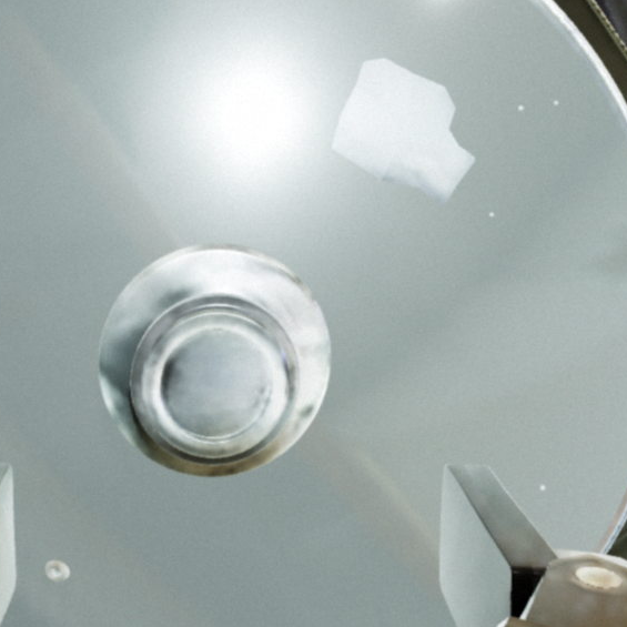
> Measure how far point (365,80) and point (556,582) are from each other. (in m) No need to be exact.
Best guess: 0.17 m.
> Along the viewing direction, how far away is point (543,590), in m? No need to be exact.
About 0.11 m from the camera.
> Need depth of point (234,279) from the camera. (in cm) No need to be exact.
24 cm or so.
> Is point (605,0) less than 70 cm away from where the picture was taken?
Yep.
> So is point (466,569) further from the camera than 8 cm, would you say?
Yep.
